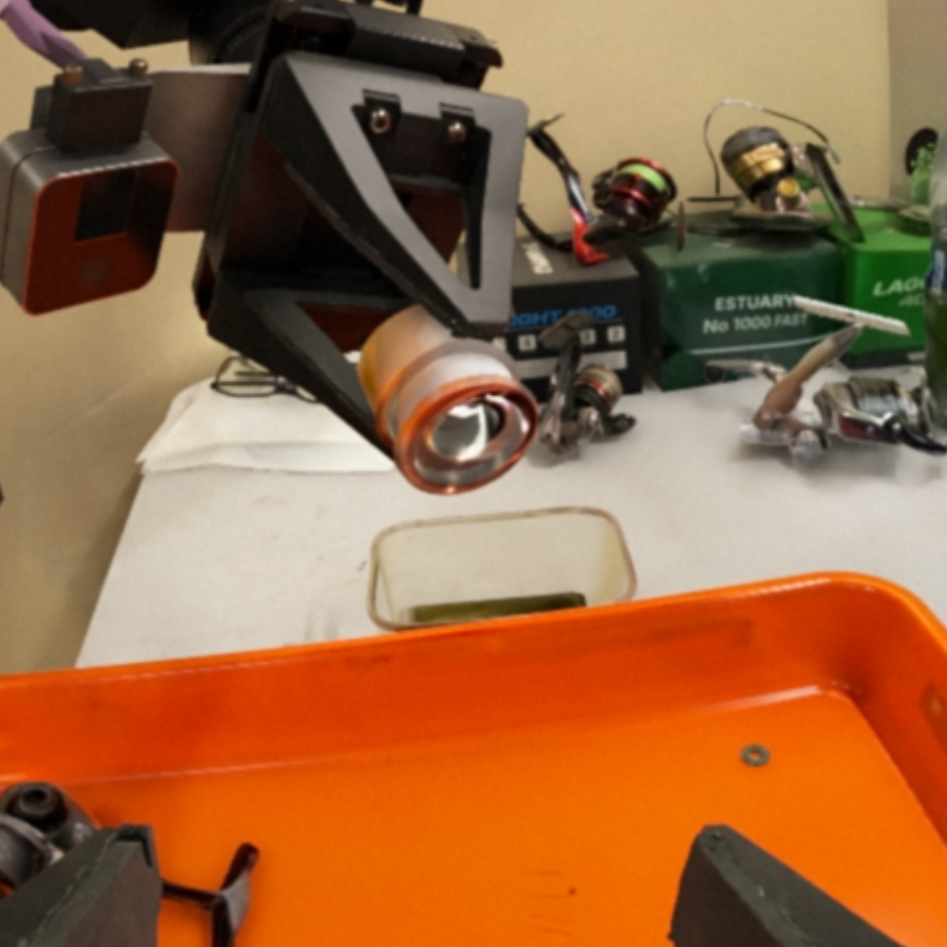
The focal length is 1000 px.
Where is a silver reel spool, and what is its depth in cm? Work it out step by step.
Position in the image: (418, 402)
Edges: (403, 310), (490, 483)
Apparent size = √((490 - 403)² + (483 - 310)²) = 194 px
Real size ≈ 4.2 cm
Distance from the camera = focal length × real size / apparent size = 1000 × 4.2 / 194 = 21.6 cm
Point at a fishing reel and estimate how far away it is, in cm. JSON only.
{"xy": [795, 422], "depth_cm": 53.7}
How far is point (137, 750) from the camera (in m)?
0.361
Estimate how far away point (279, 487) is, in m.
0.590
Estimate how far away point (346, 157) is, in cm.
21.5
